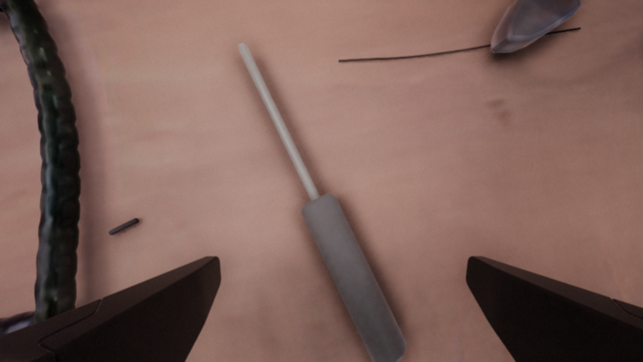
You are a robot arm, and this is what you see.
Which horizontal and vertical shift centers the end effector on the black wire harness seen at (61,236)? Answer in centimeters.
Answer:
11.3 centimetres to the left, then 0.7 centimetres up.
Which one's closer to my fingers, the spot at pixel (31,181) or the spot at pixel (579,261)?
Answer:
The spot at pixel (579,261).
Is the target, the spot at pixel (93,82), left or right of where the fingers are?
Answer:
Left.
